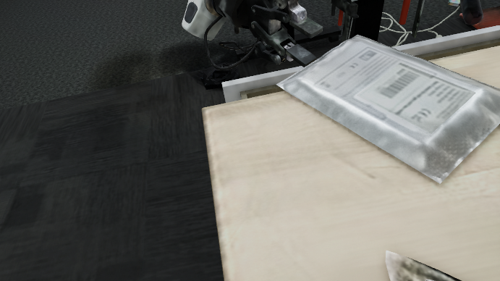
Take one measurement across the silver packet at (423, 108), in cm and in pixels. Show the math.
True size ≈ 17.9 cm
Edges: (328, 51), (480, 142)
Apparent size = sqrt((480 - 328)^2 + (142 - 51)^2) = 177 px
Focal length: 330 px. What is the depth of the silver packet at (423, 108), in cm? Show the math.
Distance from the camera = focal length * true size / apparent size = 330 * 17.9 / 177 = 33.4 cm
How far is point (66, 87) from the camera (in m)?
2.03
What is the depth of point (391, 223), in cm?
25.2
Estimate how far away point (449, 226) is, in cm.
24.4
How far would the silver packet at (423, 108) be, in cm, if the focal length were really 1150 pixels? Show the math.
Distance from the camera = focal length * true size / apparent size = 1150 * 17.9 / 177 = 116.3 cm
